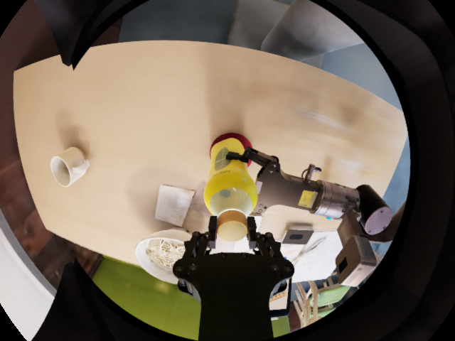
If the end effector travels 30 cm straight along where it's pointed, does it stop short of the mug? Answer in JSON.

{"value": false}

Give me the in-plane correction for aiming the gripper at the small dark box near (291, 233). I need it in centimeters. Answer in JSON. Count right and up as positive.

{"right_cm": 16.9, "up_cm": -21.8}

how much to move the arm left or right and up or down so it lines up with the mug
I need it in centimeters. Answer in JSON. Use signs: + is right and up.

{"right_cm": -37.7, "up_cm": 1.0}

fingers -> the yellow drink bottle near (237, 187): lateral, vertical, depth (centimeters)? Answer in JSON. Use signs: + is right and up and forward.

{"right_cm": 0.7, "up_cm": 2.7, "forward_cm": 3.2}

